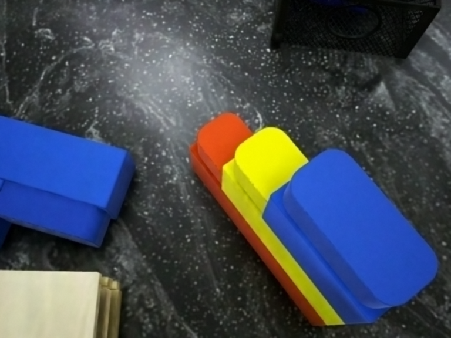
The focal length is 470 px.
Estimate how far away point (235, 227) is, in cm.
30.7
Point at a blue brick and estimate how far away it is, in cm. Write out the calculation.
Position in the image: (332, 247)
Edge pixels: (297, 170), (402, 304)
Apparent size = √((402 - 297)² + (304 - 170)²) = 170 px
Actual size ≈ 5.9 cm
Depth = focal length × actual size / apparent size = 470 × 5.9 / 170 = 16.3 cm
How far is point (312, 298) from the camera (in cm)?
24.3
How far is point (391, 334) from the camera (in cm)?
28.8
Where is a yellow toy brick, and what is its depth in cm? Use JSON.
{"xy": [268, 146], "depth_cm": 22.1}
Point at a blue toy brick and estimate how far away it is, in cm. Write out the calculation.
Position in the image: (85, 172)
Edge pixels: (43, 231), (69, 134)
Apparent size = √((69 - 43)² + (231 - 134)²) = 100 px
Actual size ≈ 6.0 cm
Depth = focal length × actual size / apparent size = 470 × 6.0 / 100 = 28.2 cm
